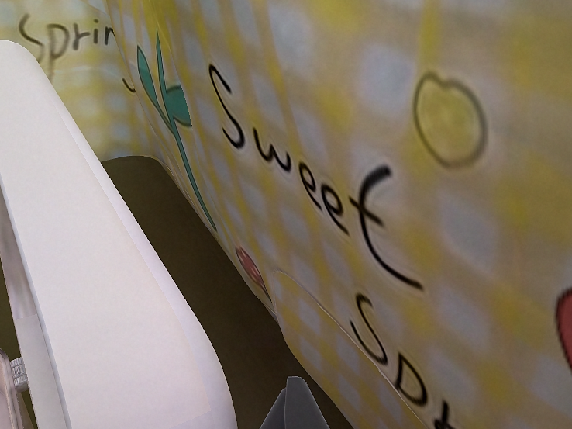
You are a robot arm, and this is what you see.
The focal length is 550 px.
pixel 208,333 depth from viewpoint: 469 millimeters
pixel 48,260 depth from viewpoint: 93 millimeters
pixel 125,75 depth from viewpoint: 700 millimeters
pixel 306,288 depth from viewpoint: 349 millimeters
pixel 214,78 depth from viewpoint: 306 millimeters
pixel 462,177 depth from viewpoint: 168 millimeters
